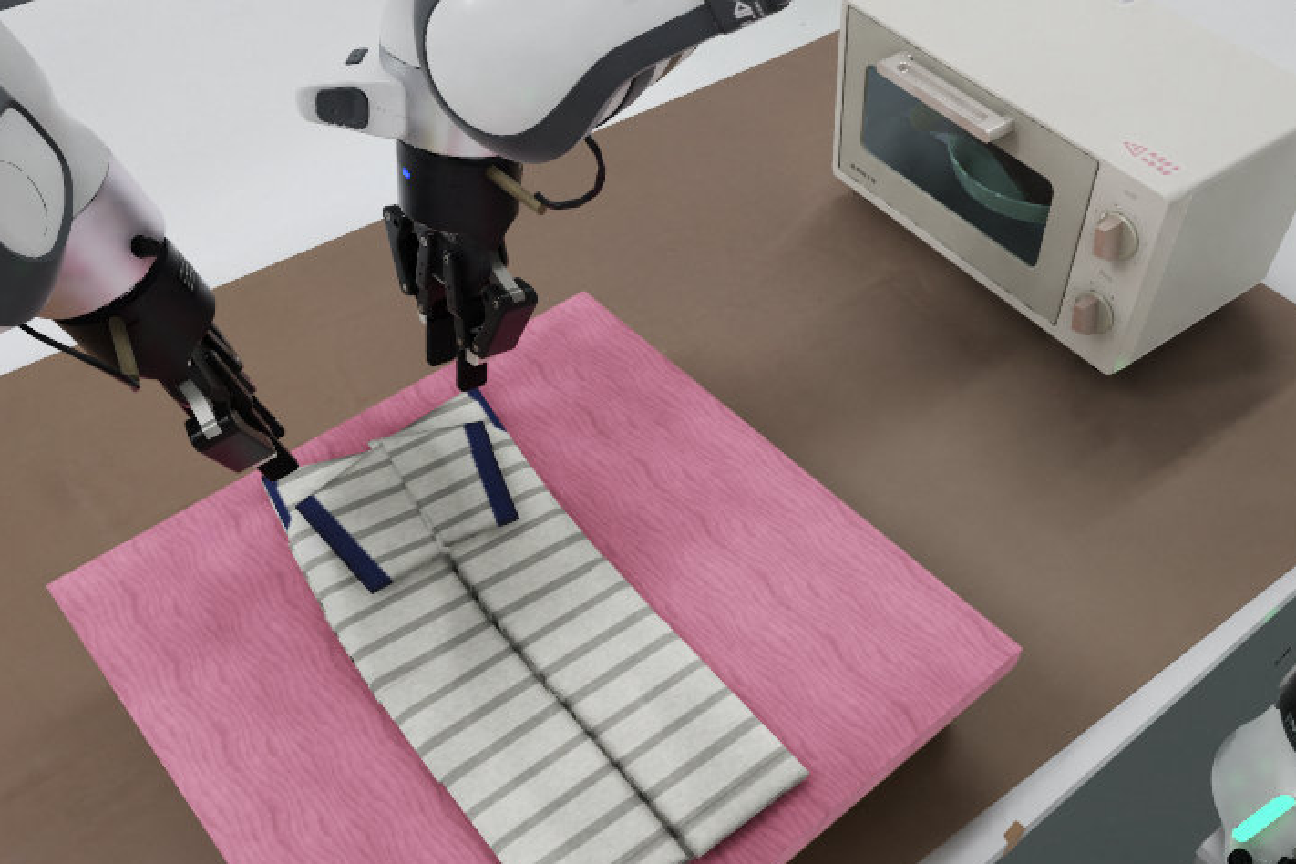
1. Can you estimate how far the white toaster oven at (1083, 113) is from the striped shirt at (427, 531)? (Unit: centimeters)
roughly 57.9 centimetres
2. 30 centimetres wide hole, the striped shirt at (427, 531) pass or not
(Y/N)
Y
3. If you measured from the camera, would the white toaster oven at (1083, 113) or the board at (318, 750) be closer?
the board
